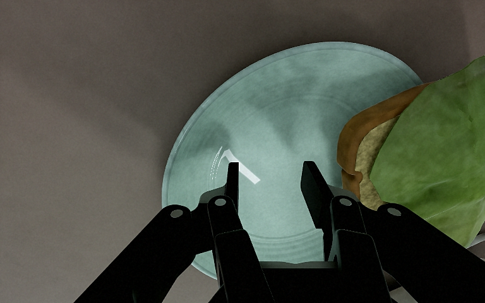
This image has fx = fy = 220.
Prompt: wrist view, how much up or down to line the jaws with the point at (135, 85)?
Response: 54 millimeters up

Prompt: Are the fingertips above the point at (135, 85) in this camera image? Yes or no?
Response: no

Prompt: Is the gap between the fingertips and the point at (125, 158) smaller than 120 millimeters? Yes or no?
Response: yes

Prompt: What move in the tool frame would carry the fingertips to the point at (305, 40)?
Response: 21 millimeters right / 78 millimeters up / 30 millimeters forward

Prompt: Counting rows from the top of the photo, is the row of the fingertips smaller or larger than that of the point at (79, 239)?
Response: smaller

